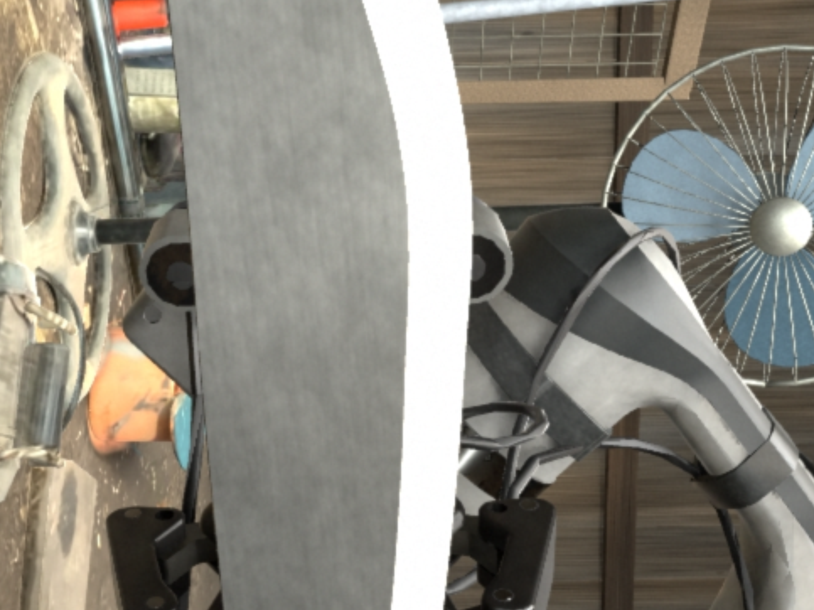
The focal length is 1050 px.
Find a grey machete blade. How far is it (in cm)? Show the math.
Location: (319, 570)
Edges: (197, 335), (468, 306)
Size in pixels = √((468 - 197)² + (335 - 306)²) = 273 px
Actual size ≈ 5.7 cm
Distance = focal length · actual size / size in pixels = 1050 · 5.7 / 273 = 21.9 cm
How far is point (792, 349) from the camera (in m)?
1.302
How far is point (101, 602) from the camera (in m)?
1.556
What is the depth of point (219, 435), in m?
0.226
